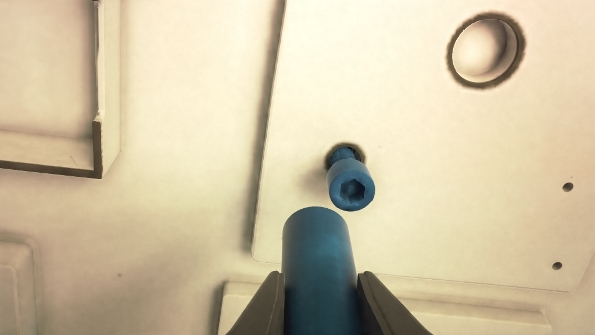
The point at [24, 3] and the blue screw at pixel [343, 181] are 0.099 meters apart.
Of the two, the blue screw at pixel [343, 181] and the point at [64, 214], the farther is the point at [64, 214].
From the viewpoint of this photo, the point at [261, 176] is 0.168 meters away.
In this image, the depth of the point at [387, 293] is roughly 0.095 meters.
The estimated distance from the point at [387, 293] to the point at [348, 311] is 0.008 meters.
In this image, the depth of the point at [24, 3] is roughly 0.152 meters.
